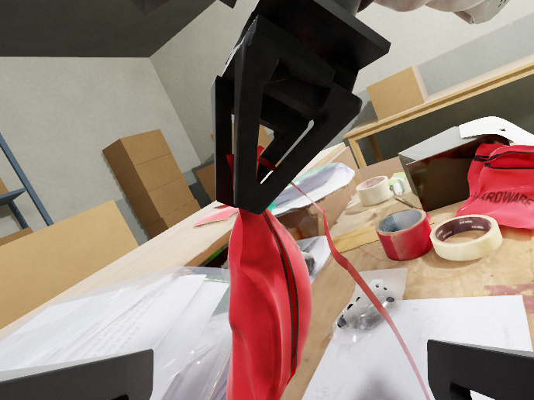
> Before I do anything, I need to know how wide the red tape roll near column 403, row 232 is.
I'd put it at 8.4 centimetres.
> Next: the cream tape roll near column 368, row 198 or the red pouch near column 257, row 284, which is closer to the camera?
Should be the red pouch.
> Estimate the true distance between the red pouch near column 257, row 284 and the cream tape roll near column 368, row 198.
The distance is about 69.4 centimetres.
